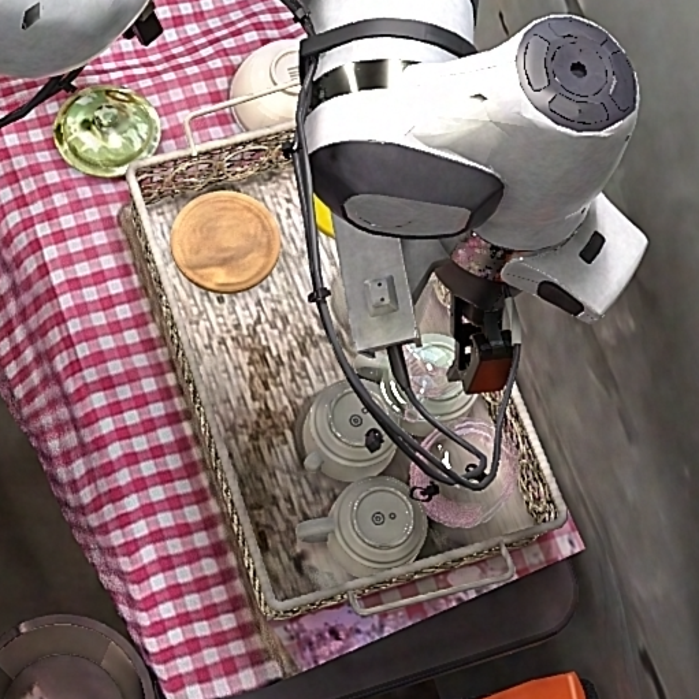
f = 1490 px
Could you estimate how far the pale grey cup @ <376, 536> is from the camera? Answer: Approx. 3.9 ft.
I need to know which is nearer the camera, the rectangular woven basket @ <266, 376> or point <21, 650>. Answer: The rectangular woven basket @ <266, 376>.
Can you measure point <147, 279> to the rectangular woven basket @ <266, 376>? Answer: Approx. 0.5 ft.
Identify the one closer to the camera: point <374, 679> or point <551, 208>. Answer: Point <551, 208>.
